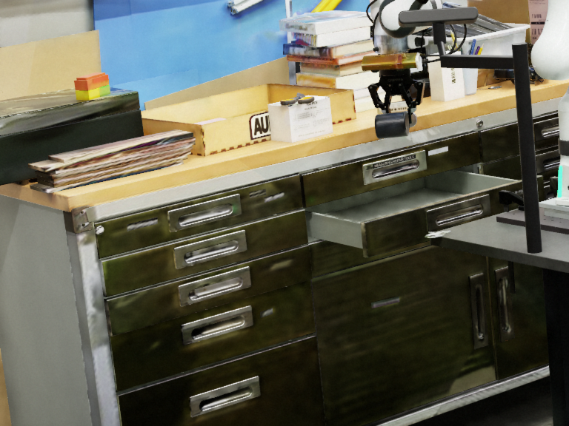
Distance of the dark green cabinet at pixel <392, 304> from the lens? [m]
Approx. 4.54 metres
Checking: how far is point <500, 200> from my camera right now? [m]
Approx. 4.16 metres
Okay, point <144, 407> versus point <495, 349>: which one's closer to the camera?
Point <144, 407>
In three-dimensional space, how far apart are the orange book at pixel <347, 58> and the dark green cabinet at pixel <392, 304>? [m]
Approx. 0.66 metres
